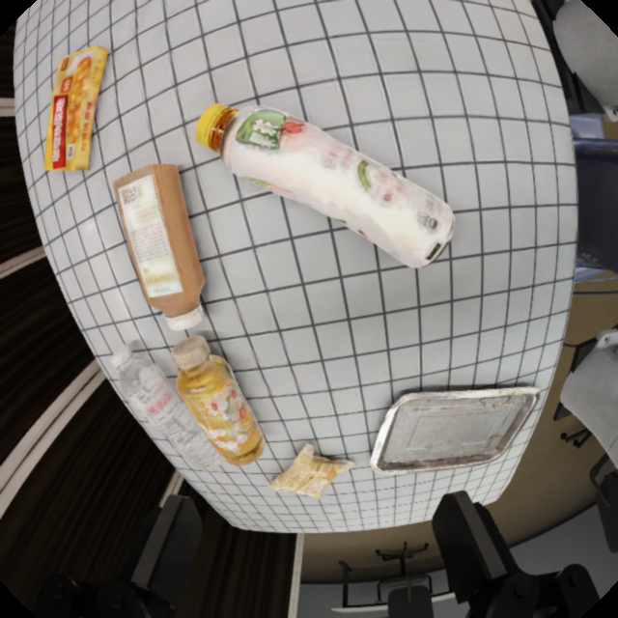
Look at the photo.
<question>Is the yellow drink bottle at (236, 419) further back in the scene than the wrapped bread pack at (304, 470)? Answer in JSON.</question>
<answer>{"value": false}</answer>
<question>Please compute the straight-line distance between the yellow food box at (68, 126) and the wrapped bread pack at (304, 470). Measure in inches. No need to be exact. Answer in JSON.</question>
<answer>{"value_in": 22}</answer>
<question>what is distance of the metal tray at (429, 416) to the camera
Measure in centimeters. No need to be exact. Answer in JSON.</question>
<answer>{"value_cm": 35}</answer>
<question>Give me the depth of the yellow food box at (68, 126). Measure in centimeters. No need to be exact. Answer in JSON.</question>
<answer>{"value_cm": 19}</answer>
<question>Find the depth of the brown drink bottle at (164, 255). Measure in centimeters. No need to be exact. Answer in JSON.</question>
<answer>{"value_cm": 22}</answer>
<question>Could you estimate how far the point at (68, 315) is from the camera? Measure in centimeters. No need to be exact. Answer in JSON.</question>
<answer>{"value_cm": 68}</answer>
